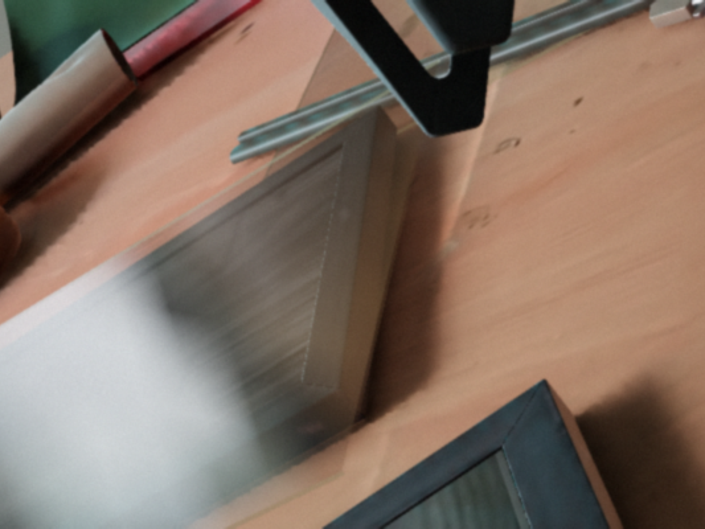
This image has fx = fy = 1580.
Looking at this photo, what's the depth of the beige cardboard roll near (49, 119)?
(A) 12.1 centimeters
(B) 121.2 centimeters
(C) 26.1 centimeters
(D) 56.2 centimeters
(B) 121.2 centimeters
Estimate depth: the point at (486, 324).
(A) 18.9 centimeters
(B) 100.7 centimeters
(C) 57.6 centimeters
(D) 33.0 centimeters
(C) 57.6 centimeters
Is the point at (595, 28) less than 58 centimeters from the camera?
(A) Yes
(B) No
(B) No
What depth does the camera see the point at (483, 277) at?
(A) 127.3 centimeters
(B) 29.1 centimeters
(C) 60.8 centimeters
(C) 60.8 centimeters
